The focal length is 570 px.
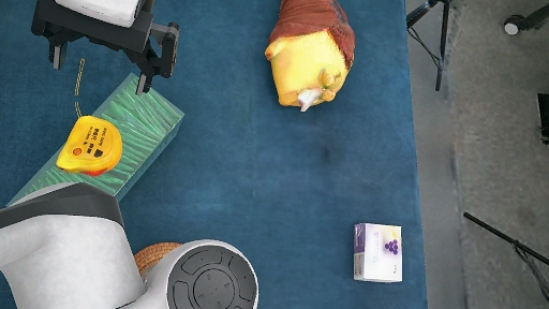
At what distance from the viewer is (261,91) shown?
37.05 inches

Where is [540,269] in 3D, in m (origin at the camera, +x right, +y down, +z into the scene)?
(0.861, 0.372, 1.839)

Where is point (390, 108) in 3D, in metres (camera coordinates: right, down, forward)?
(0.204, -0.080, 1.000)

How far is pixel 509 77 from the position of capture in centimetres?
200.7

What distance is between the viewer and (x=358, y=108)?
982 mm

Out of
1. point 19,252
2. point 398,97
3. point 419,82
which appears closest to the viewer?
point 19,252

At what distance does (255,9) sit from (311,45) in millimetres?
153

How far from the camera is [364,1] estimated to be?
1043mm

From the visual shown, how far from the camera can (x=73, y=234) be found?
0.427m

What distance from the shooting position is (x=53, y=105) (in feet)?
2.771

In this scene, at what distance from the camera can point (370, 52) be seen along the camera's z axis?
3.343ft

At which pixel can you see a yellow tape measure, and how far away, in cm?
(97,149), 71.1 cm

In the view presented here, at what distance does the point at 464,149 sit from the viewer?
187.9cm

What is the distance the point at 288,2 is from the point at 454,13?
1.270 metres

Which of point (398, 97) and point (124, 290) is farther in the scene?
point (398, 97)

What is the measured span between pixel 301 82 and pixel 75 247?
52.8cm

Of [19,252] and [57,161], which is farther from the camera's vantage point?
[57,161]

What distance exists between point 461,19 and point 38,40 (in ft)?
5.150
